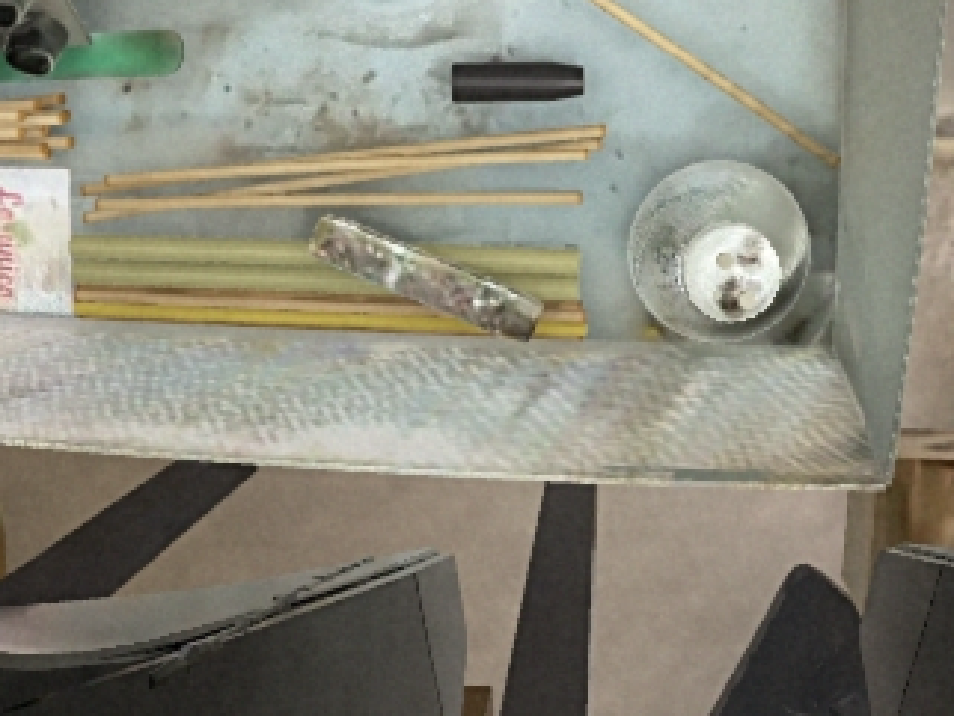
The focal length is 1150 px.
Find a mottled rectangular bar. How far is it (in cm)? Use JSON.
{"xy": [444, 292], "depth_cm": 28.9}
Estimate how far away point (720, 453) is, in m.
0.236
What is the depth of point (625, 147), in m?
0.298
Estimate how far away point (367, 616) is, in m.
0.062
